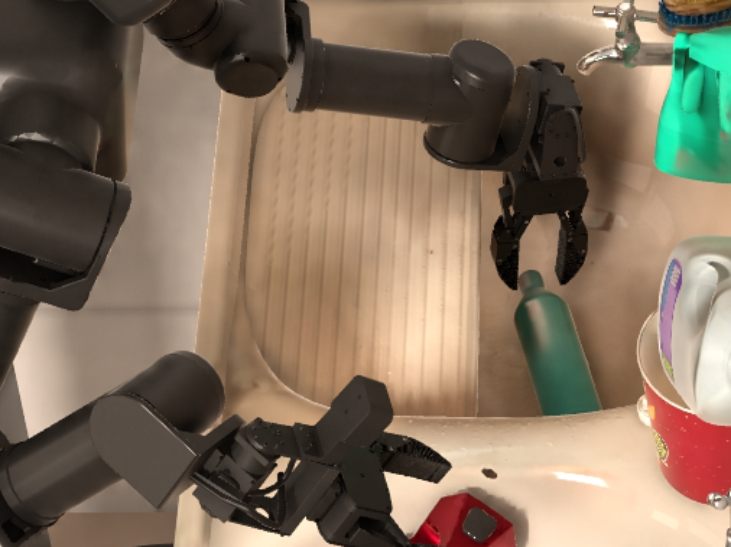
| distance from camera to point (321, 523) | 3.12 meters. |
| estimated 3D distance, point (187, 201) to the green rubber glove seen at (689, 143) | 0.84 meters. |
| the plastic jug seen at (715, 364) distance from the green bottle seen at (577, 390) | 0.66 meters. |
